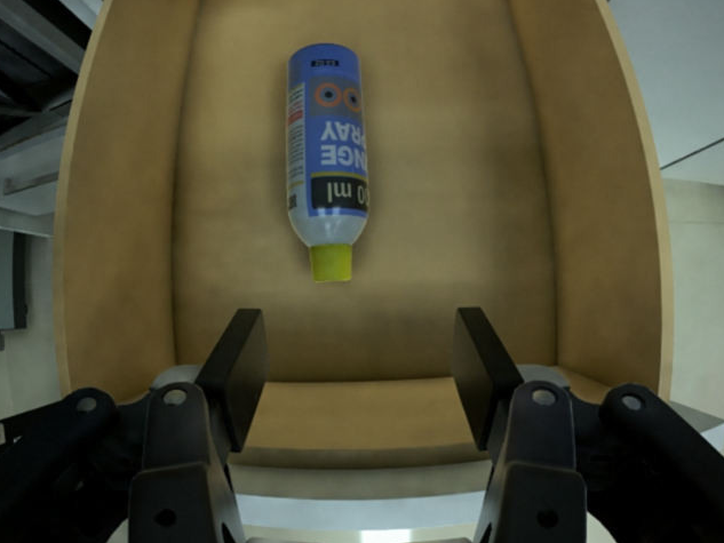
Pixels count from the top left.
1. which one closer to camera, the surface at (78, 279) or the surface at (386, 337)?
The surface at (78, 279).
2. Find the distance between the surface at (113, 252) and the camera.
~245 millimetres.
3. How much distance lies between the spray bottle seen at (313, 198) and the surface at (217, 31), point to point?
~271 millimetres.
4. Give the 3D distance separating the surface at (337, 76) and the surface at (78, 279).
~247 millimetres.
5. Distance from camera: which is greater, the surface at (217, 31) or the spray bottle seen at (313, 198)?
The surface at (217, 31).
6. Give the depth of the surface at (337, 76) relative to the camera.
~273 millimetres.
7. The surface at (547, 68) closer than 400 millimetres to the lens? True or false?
True.
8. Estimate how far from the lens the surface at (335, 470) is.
~175 millimetres.
